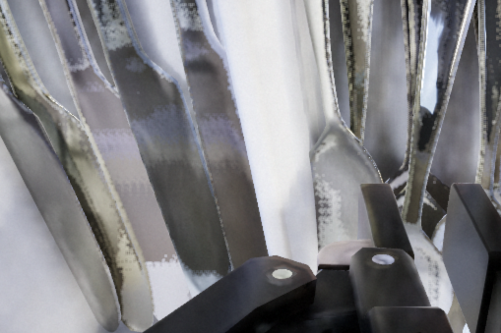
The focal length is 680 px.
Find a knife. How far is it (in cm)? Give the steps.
Location: (157, 91)
Edge pixels: (125, 113), (182, 91)
Apparent size = √((182 - 125)² + (113 - 91)²) = 61 px
Physical size ≈ 1.8 cm
Depth = focal length × physical size / apparent size = 680 × 1.8 / 61 = 20.1 cm
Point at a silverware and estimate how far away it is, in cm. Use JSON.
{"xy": [128, 183], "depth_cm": 22.2}
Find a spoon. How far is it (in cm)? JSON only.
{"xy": [500, 19], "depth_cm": 16.6}
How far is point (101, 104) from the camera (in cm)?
20.3
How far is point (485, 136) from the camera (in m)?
0.181
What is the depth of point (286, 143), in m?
0.171
